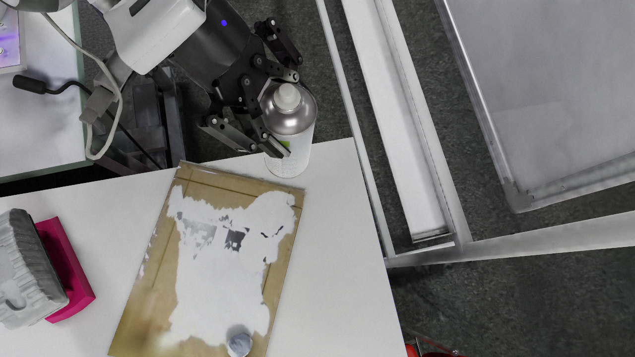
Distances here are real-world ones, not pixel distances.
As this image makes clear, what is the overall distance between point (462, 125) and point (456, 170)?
19.9 centimetres

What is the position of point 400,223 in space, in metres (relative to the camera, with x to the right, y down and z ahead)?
(0.307, 0.167, 1.317)

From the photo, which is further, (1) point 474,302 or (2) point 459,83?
(2) point 459,83

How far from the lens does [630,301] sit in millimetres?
1303

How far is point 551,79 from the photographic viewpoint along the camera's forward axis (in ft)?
1.156

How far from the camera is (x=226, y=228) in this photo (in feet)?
1.781

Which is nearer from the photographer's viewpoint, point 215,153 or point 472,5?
point 472,5

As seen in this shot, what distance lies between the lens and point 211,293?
0.517 m

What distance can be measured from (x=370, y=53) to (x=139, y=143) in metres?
0.845

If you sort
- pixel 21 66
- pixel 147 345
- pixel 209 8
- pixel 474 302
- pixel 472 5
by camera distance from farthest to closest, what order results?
pixel 474 302 → pixel 21 66 → pixel 147 345 → pixel 472 5 → pixel 209 8

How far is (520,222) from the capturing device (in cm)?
135.2

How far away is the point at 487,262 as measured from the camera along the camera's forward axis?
1303 millimetres

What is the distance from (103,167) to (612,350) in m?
1.932

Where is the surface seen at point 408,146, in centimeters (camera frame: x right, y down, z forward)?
(17.3, -6.2, 67.8)

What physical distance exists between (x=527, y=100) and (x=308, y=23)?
4.262ft

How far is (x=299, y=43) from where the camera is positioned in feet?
4.880

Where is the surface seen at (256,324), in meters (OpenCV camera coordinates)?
(-0.088, 0.210, 0.510)

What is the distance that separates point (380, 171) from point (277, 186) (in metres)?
0.856

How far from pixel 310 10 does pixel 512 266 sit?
1311mm

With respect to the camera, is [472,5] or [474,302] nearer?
[472,5]

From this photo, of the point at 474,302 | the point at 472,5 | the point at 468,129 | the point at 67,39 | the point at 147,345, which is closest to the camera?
the point at 67,39

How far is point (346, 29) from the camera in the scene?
4.996 feet

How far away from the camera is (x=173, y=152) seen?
1228mm
